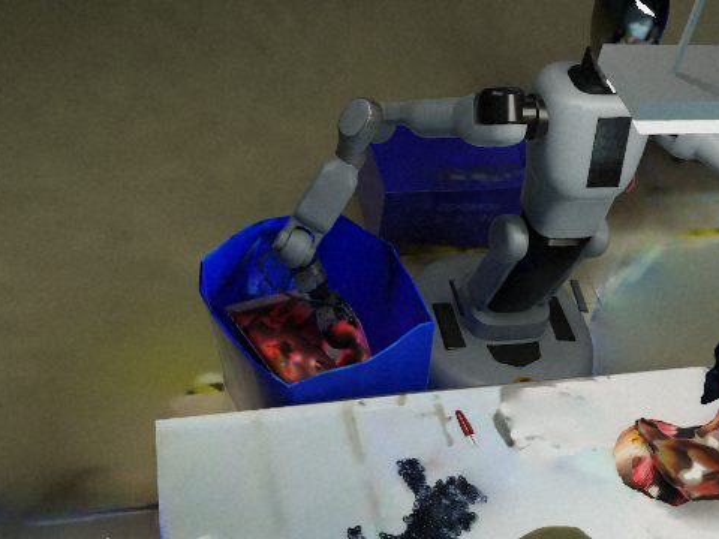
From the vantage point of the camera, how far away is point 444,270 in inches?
107.88

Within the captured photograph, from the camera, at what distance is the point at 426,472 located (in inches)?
74.22

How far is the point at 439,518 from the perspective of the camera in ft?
5.924

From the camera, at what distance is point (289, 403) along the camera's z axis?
2.001 metres

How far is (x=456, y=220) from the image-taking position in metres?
3.062

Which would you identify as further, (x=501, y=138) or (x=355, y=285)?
(x=355, y=285)

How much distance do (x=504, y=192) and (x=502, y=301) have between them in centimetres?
66.0

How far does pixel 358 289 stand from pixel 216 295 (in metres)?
0.381

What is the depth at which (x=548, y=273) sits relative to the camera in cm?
225.6

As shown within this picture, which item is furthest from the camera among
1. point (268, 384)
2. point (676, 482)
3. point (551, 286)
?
point (551, 286)

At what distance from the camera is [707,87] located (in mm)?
1180

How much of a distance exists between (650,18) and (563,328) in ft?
3.624

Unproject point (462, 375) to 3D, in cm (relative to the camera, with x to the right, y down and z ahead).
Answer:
(28.0, 28.9, 245.3)

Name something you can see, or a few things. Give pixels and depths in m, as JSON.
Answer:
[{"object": "printed bag", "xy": [632, 460], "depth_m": 1.932}]

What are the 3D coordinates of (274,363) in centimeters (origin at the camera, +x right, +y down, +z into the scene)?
(-21.0, 23.3, 225.1)

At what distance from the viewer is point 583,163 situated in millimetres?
1936

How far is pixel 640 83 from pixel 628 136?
0.782 m
